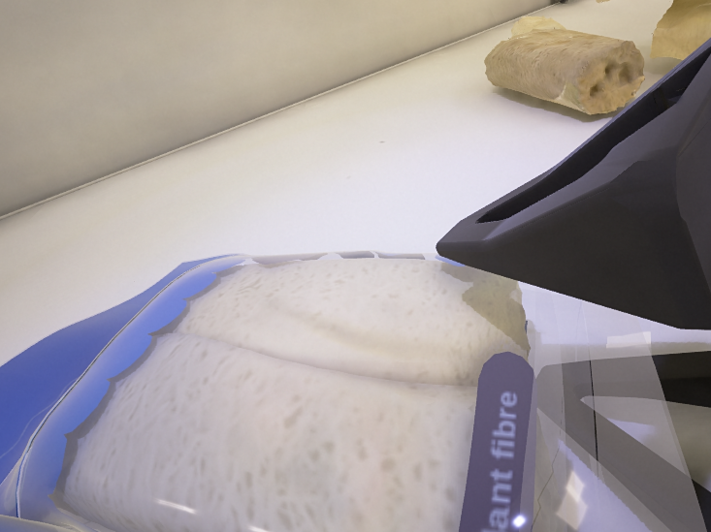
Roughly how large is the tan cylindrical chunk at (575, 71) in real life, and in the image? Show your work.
True size ≈ 15.3 cm
Edge pixels: (487, 55), (642, 83)
Size in pixels = √((642 - 487)² + (83 - 55)²) = 158 px
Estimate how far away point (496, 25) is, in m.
0.723
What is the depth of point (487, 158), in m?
0.312
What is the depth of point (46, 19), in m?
0.373
